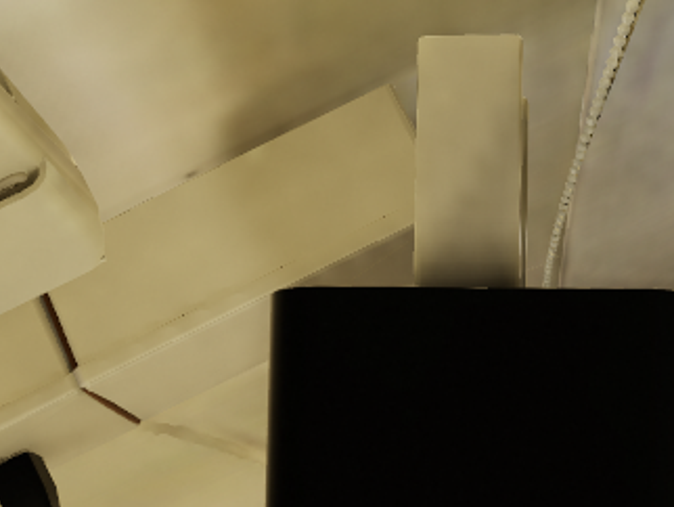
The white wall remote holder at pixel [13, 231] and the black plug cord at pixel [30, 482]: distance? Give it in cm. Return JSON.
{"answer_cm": 12.9}
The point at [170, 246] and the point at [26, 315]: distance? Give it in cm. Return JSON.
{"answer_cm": 4.8}
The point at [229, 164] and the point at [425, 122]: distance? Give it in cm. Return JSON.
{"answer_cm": 37.6}
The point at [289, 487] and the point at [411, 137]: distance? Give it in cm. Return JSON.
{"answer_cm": 38.4}
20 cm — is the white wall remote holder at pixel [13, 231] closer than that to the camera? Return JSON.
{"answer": false}
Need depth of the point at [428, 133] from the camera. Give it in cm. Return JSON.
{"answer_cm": 8.8}
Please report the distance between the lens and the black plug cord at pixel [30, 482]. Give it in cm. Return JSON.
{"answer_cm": 47.3}
